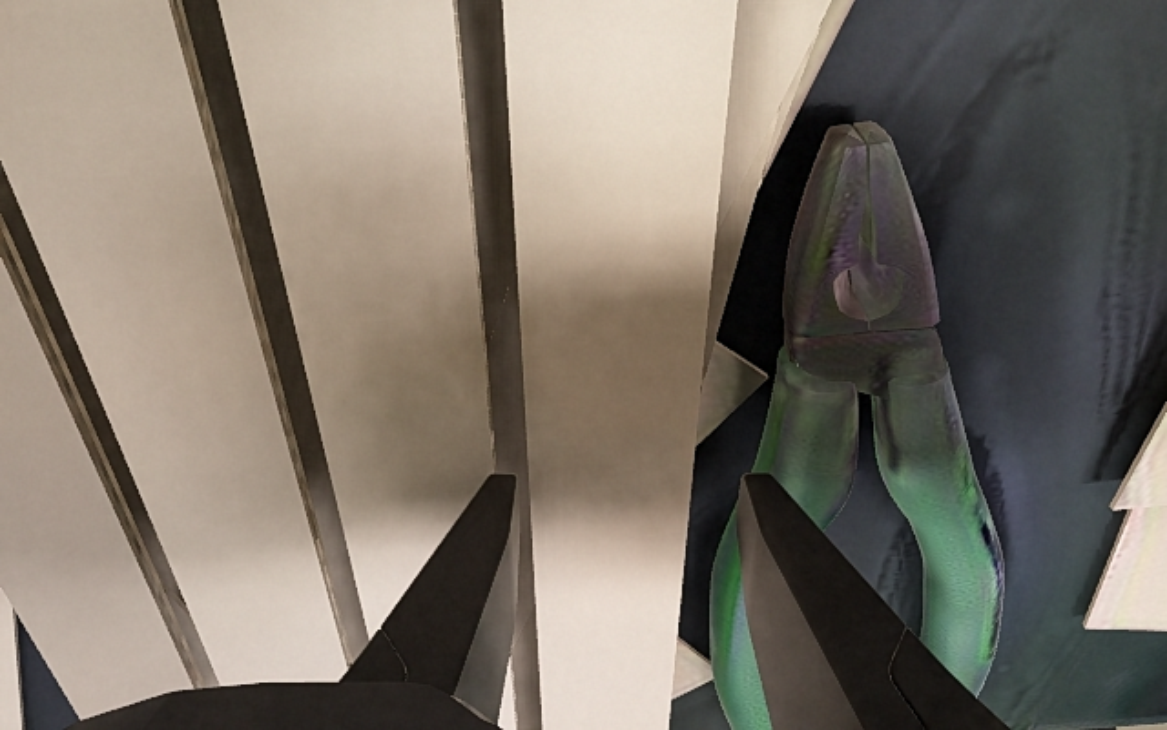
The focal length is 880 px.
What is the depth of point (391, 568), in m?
0.15
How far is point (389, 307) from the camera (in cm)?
12.2
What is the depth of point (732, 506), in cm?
17.4
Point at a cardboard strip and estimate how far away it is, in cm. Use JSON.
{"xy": [624, 190], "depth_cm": 11.2}
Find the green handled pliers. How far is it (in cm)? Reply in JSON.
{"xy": [846, 198], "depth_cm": 11.9}
